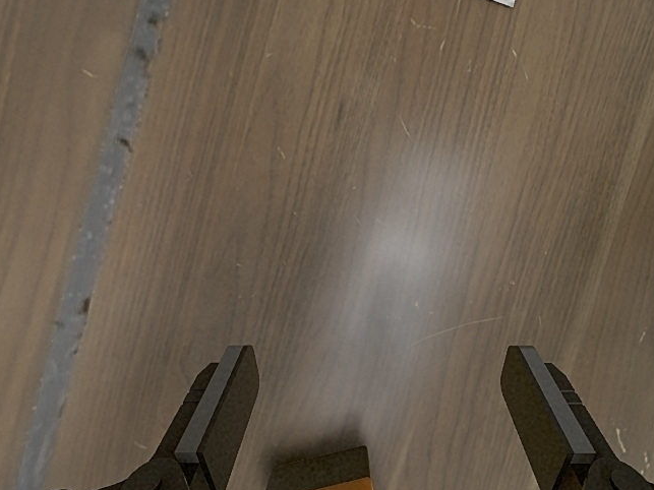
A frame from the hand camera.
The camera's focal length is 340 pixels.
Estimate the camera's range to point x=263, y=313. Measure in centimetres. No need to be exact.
It's 25 cm away.

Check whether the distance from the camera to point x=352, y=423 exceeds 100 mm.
Yes.

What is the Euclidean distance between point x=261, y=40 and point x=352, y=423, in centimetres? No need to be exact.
Just about 28 cm.

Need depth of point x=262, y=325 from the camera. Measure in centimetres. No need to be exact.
Depth: 25 cm.

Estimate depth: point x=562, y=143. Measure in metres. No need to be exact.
Roughly 0.23 m.

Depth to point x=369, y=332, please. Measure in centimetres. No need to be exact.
Its depth is about 25 cm.

